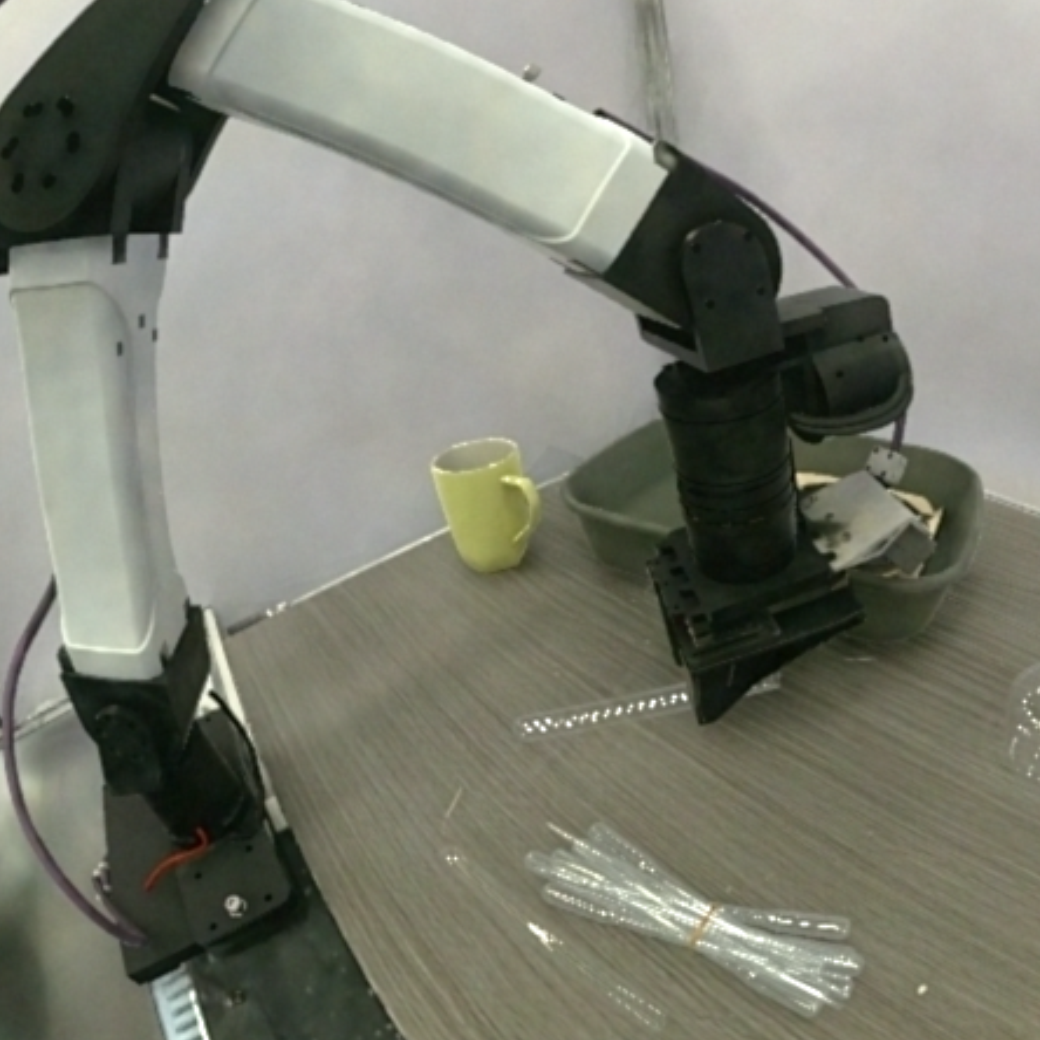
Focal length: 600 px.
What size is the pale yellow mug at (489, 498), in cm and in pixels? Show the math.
Actual size ≈ 12.6 cm
Opposite edges: (470, 441), (512, 567)
Size in pixels = sqrt((512 - 470)^2 + (567 - 441)^2) = 133 px
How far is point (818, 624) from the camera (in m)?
0.29
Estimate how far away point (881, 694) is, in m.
0.37
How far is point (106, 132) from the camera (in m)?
0.11
